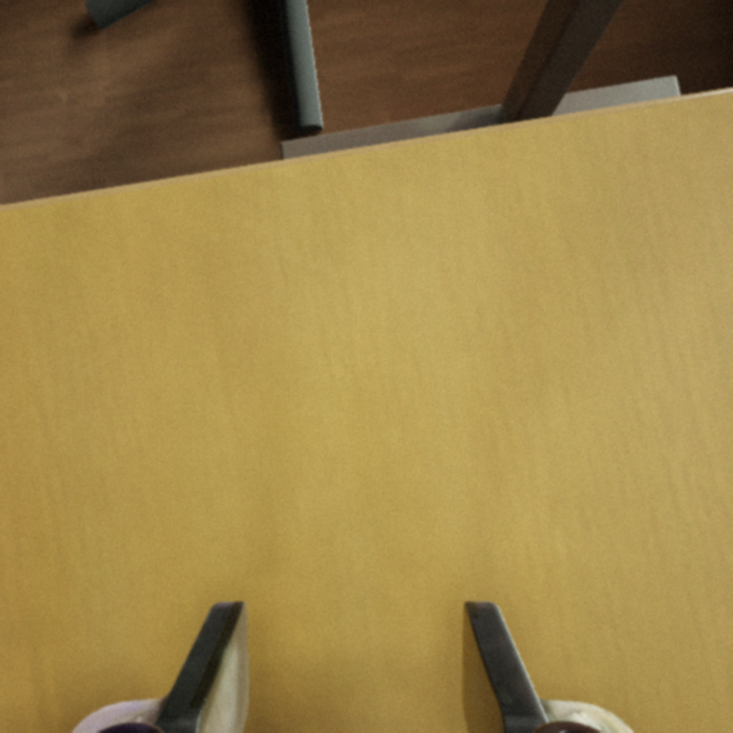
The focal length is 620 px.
Distance from camera to pixel 33,514: does it exceed 7 centimeters?
Options: Yes | No
=> Yes
Pixel 571,473 is less than 29 centimeters from camera, true?
Options: Yes | No
=> Yes
At what distance from the camera does pixel 613,142 appear?
Options: 29.6 centimeters | 14.2 centimeters
=> 14.2 centimeters
Tell which is farther away: pixel 458,726 or pixel 264,7.
Options: pixel 264,7 | pixel 458,726
=> pixel 264,7
Range to pixel 99,490?
Options: 13.7 centimeters | 8.9 centimeters
=> 13.7 centimeters
Is pixel 381,474 out past 30 centimeters from the camera?
Options: Yes | No
=> No
I want to know how far pixel 381,474 is from pixel 99,490.
Options: 3.0 centimeters | 6.2 centimeters
=> 6.2 centimeters
